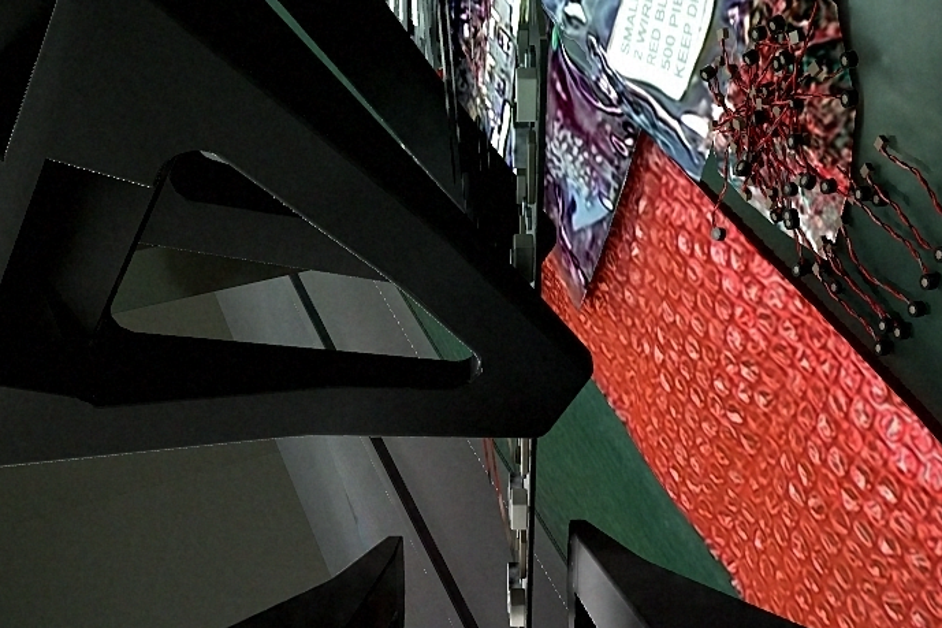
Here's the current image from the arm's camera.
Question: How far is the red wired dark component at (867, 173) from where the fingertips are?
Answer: 18.5 cm.

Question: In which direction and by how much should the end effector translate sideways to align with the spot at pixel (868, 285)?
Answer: 11.6 cm right.

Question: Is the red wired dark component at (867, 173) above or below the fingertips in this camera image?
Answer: Above.

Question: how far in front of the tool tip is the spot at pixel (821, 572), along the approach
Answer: 15.7 cm.

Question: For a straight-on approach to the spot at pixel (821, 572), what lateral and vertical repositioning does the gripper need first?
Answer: 11.8 cm right / 10.9 cm down.

